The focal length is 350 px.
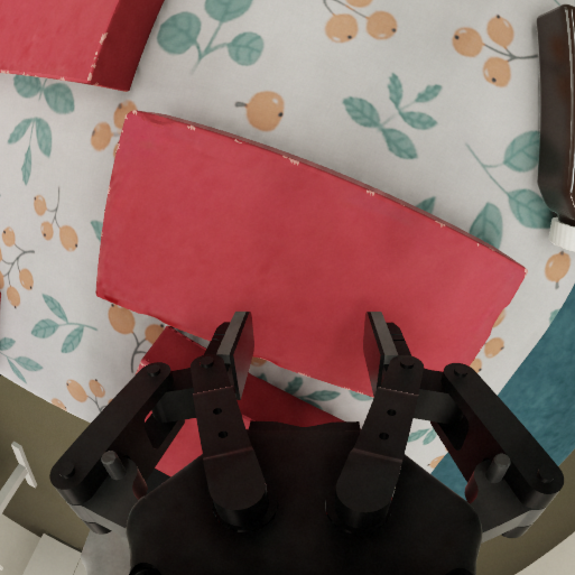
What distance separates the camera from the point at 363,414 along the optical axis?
0.276 m

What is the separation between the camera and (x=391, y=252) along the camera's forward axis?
0.170 m

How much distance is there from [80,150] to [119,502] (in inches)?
9.13

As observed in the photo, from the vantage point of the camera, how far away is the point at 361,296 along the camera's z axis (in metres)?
0.181

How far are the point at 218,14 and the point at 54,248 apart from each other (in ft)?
0.701

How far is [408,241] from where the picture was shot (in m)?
0.167

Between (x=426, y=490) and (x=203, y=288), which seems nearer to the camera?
(x=426, y=490)

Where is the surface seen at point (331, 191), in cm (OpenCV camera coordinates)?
(2.0, -4.6, 16.1)

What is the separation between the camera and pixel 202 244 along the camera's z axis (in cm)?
17.8

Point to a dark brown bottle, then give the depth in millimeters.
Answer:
[573, 131], 139 millimeters

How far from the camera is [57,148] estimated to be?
0.208m

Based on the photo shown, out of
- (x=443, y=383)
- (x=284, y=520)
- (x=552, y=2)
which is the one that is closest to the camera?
(x=284, y=520)

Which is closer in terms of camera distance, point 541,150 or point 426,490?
point 426,490

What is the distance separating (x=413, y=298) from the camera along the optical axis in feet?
0.586

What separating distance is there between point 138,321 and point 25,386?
21.2 cm

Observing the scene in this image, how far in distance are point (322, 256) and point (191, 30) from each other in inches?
6.58

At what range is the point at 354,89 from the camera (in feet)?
0.599

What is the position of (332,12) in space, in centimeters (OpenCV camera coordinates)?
(2.3, -16.6, 16.4)
